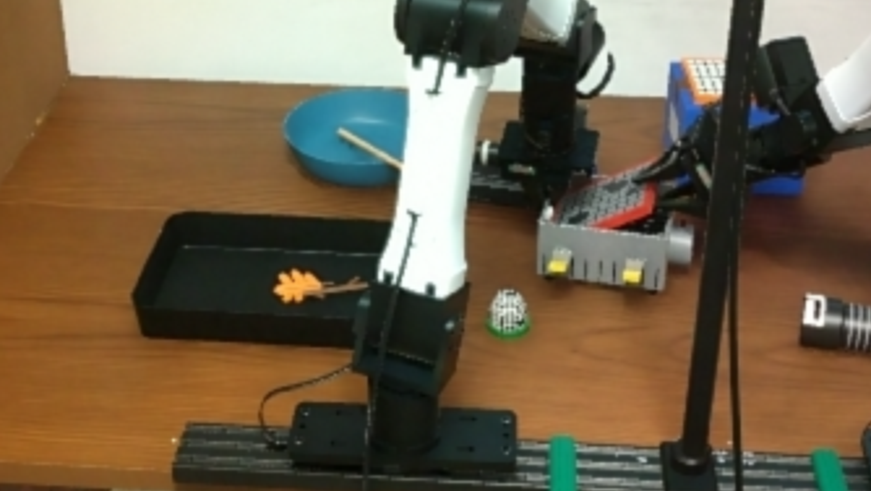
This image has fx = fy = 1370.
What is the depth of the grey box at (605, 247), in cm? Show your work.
Physical size ≈ 16.5 cm
Edges: (537, 243), (690, 254)
Size in pixels = √((690 - 537)² + (254 - 243)²) = 153 px
Distance = focal length × physical size / size in pixels = 1370 × 16.5 / 153 = 147.7 cm
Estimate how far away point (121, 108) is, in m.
1.859
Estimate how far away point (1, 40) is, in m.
1.665
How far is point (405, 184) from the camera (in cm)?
114.1
